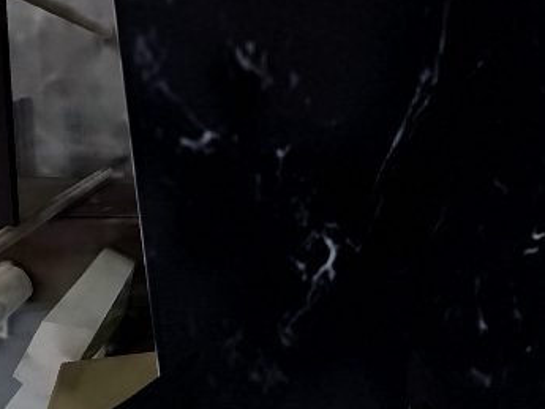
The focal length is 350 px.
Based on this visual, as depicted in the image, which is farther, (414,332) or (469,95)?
(414,332)

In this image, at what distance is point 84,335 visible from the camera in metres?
0.540

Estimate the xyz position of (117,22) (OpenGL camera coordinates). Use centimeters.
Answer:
(-4.7, 5.6, -12.2)

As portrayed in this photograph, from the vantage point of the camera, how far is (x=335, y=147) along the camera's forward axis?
0.137 metres

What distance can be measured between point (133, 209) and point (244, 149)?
68.1 cm

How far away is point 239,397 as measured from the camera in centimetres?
17.0

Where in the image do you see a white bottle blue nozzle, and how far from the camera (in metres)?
[7, 285], 0.666 metres

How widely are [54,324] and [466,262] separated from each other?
56.7 centimetres

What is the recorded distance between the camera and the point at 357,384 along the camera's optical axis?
0.174 meters

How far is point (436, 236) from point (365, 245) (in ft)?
0.113

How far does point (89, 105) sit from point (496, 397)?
1.021 m

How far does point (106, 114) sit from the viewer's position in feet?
3.144

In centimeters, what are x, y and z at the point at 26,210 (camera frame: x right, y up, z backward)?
(-46.0, -1.8, -73.0)

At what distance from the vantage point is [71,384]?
483 mm

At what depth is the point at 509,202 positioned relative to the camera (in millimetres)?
150

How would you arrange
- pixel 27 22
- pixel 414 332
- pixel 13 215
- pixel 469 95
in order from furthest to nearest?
pixel 27 22
pixel 13 215
pixel 414 332
pixel 469 95

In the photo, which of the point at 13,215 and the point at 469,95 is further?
the point at 13,215

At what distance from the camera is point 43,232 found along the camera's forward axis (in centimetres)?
70.4
